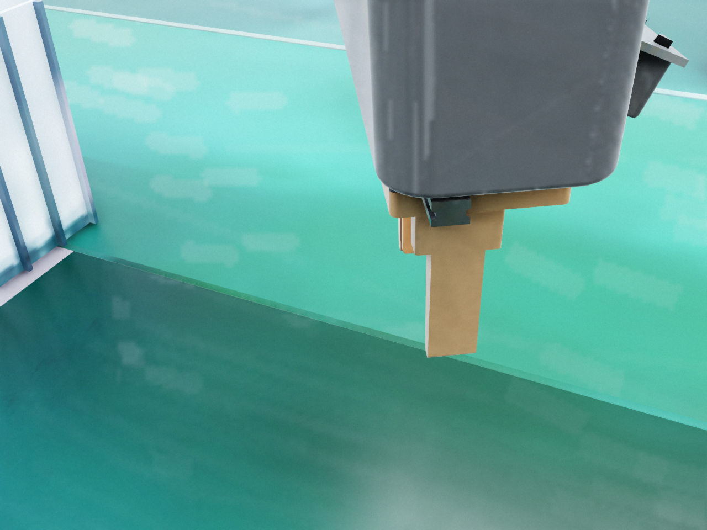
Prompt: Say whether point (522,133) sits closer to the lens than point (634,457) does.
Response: yes

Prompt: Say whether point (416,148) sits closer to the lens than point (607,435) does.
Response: yes

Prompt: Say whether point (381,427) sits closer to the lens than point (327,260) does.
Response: yes

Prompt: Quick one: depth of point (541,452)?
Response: The distance from the camera to point (541,452) is 34 cm.

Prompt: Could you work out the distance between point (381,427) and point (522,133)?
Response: The distance from point (381,427) to point (522,133) is 24 cm.

